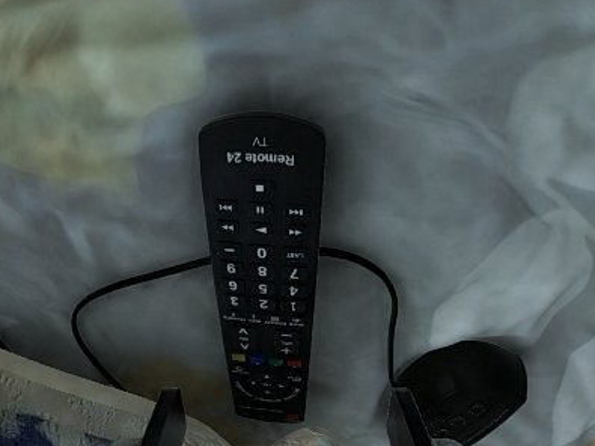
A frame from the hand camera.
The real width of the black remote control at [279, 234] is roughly 1.9in.
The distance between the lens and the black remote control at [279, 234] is 6.9in.
